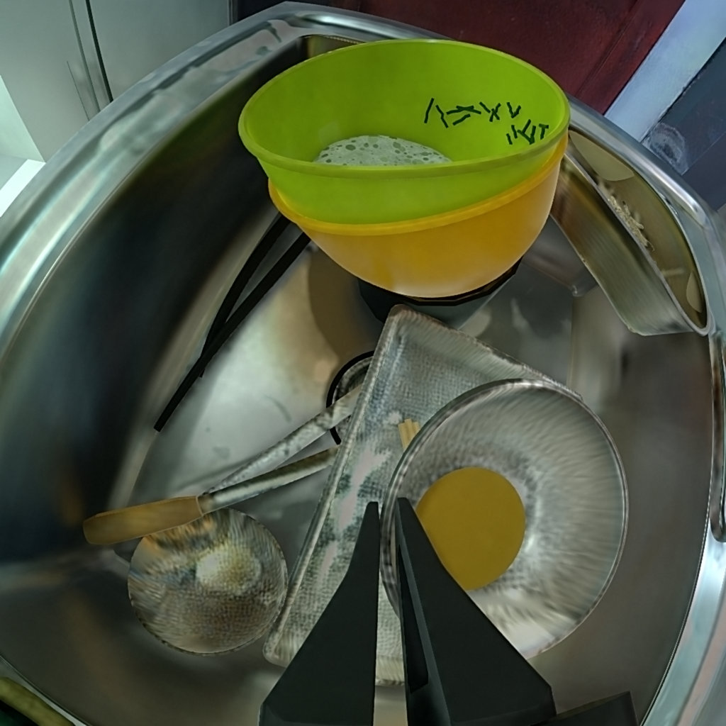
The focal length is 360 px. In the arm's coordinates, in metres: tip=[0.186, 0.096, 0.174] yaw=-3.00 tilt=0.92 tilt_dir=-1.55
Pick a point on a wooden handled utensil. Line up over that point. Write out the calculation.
Wooden handled utensil: at (186, 510)
Spot straight below the gripper: (338, 494)
Error right in the picture ≈ -0.111 m
Error up in the picture ≈ -0.018 m
Picture right, in the arm's axes = (cos(yaw), sin(yaw)) = (cos(-3.00), sin(-3.00)) = (-0.990, -0.141)
Picture up, in the arm's axes = (-sin(yaw), cos(yaw)) = (0.141, -0.990)
Move = error right × picture right + error up × picture up = -0.111 × (-0.990, -0.141) + (-0.018) × (0.141, -0.990) = (0.107, 0.033) m
Goal = tip + move = (0.186, 0.096) + (0.107, 0.033) = (0.293, 0.129) m
Length of the move = √(0.107² + 0.033²) = 0.112 m
Lined up before moving (within 0.02 m)? 0.112 ≥ 0.02, so no
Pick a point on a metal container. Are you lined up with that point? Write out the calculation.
Metal container: at (581, 205)
Spot straight below the gripper: (338, 494)
Error right in the picture ≈ 0.175 m
Error up in the picture ≈ 0.205 m
Picture right, in the arm's axes = (cos(yaw), sin(yaw)) = (cos(-3.00), sin(-3.00)) = (-0.990, -0.141)
Picture up, in the arm's axes = (-sin(yaw), cos(yaw)) = (0.141, -0.990)
Move = error right × picture right + error up × picture up = 0.175 × (-0.990, -0.141) + 0.205 × (0.141, -0.990) = (-0.144, -0.228) m
Goal = tip + move = (0.186, 0.096) + (-0.144, -0.228) = (0.042, -0.132) m
Length of the move = √((-0.144)² + (-0.228)²) = 0.270 m
Lined up (within 0.02 m)? 0.270 ≥ 0.02, so no
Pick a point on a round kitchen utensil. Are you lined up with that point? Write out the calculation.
Round kitchen utensil: at (203, 563)
Spot straight below the gripper: (338, 494)
Error right in the picture ≈ -0.112 m
Error up in the picture ≈ -0.068 m
Picture right, in the arm's axes = (cos(yaw), sin(yaw)) = (cos(-3.00), sin(-3.00)) = (-0.990, -0.141)
Picture up, in the arm's axes = (-sin(yaw), cos(yaw)) = (0.141, -0.990)
Move = error right × picture right + error up × picture up = -0.112 × (-0.990, -0.141) + (-0.068) × (0.141, -0.990) = (0.101, 0.083) m
Goal = tip + move = (0.186, 0.096) + (0.101, 0.083) = (0.287, 0.179) m
Length of the move = √(0.101² + 0.083²) = 0.131 m
Lined up (within 0.02 m)? 0.131 ≥ 0.02, so no
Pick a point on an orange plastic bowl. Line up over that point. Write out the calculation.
Orange plastic bowl: at (504, 224)
Spot straight below the gripper: (338, 494)
Error right in the picture ≈ 0.072 m
Error up in the picture ≈ 0.139 m
Picture right, in the arm's axes = (cos(yaw), sin(yaw)) = (cos(-3.00), sin(-3.00)) = (-0.990, -0.141)
Picture up, in the arm's axes = (-sin(yaw), cos(yaw)) = (0.141, -0.990)
Move = error right × picture right + error up × picture up = 0.072 × (-0.990, -0.141) + 0.139 × (0.141, -0.990) = (-0.052, -0.148) m
Goal = tip + move = (0.186, 0.096) + (-0.052, -0.148) = (0.134, -0.052) m
Length of the move = √((-0.052)² + (-0.148)²) = 0.157 m
Lined up before moving (within 0.02 m)? 0.157 ≥ 0.02, so no
